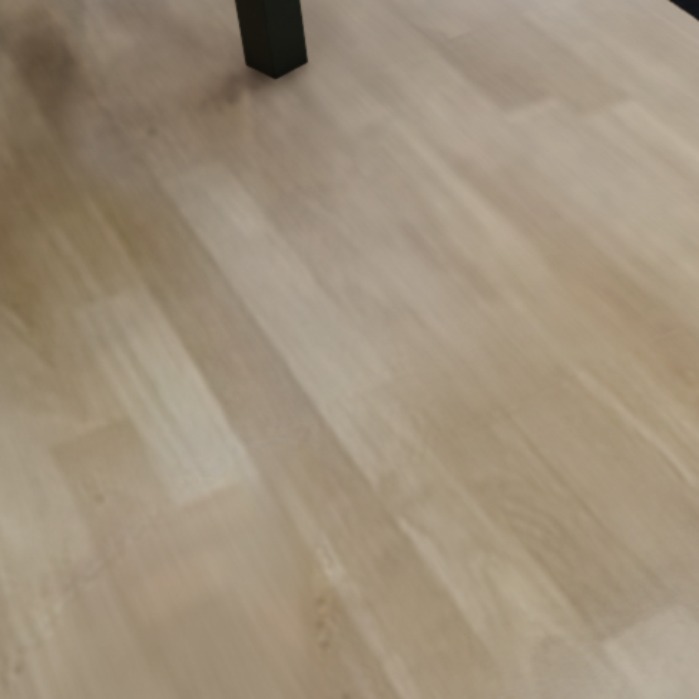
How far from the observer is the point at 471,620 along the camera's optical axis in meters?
0.32

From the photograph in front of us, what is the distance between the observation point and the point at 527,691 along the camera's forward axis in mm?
305

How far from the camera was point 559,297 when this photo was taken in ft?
1.38

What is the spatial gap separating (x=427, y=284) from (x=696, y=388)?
0.10 metres

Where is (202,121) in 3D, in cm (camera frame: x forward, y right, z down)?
(52.6, -6.1, -9.6)

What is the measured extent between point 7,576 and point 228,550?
63 millimetres

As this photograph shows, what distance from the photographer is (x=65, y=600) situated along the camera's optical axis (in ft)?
1.12

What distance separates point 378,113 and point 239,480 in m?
0.21

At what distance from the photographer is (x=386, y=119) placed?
1.695ft

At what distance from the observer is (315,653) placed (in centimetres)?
32.1

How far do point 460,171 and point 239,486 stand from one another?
17.9 centimetres

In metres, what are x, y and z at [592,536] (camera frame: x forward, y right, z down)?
(0.341, 0.070, 0.054)

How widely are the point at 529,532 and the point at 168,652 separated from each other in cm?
10.7

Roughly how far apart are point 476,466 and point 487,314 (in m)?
0.07

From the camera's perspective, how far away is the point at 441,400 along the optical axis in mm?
389

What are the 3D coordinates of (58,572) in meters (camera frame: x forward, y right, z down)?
(0.350, -0.083, 0.064)

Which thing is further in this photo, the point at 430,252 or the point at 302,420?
the point at 430,252

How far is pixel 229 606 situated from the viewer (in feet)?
1.10

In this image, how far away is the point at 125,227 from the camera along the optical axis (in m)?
0.47
